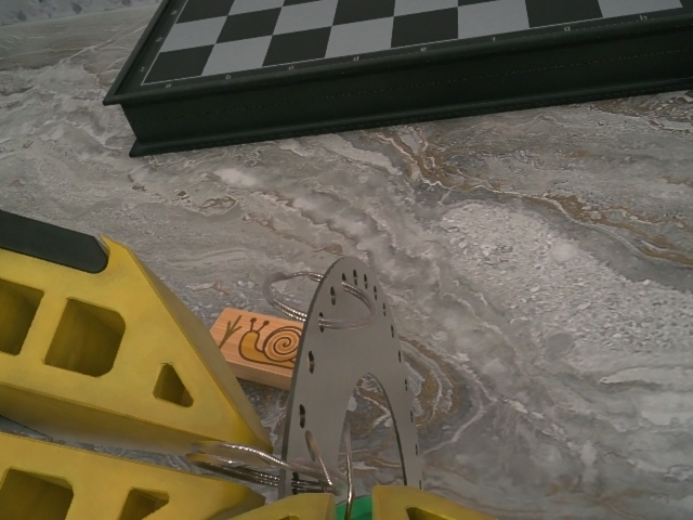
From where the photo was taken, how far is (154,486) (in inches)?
4.01

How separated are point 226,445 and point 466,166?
0.327m

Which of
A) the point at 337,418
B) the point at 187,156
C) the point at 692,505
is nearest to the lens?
the point at 337,418

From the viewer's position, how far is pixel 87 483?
0.101 meters

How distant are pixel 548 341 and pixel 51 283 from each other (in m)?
0.239

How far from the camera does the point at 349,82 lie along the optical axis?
435 mm

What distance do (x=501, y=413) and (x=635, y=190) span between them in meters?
0.144

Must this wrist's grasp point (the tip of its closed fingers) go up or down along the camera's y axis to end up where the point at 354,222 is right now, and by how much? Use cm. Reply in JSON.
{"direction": "up", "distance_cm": 5.4}

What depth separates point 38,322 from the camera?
0.109 metres

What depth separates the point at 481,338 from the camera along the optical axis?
318 millimetres

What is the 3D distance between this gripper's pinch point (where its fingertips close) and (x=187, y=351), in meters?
0.034

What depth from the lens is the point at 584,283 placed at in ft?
1.077

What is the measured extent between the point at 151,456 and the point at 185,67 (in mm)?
259

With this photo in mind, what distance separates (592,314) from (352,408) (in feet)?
0.359

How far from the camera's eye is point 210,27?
0.504m

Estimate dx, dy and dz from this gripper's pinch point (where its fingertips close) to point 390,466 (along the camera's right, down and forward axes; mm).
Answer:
(16, 45, 187)

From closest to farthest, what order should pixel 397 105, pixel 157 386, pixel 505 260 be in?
1. pixel 157 386
2. pixel 505 260
3. pixel 397 105

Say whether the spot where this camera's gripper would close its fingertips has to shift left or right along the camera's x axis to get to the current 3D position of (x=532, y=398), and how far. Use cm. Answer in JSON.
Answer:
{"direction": "right", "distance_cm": 7.2}

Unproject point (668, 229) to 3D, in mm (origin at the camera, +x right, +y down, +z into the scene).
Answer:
(148, -14, 341)

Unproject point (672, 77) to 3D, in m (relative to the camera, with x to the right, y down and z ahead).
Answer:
(0.182, -0.102, 0.413)

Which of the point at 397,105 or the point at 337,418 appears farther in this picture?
the point at 397,105

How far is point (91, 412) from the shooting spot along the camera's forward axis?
0.356ft

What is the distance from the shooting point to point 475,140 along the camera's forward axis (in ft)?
1.378

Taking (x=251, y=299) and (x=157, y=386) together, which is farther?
(x=251, y=299)

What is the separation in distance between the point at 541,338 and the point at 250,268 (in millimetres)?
152

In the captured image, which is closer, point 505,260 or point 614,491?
point 614,491

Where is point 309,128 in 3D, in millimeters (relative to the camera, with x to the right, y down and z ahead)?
(-23, -81, 457)
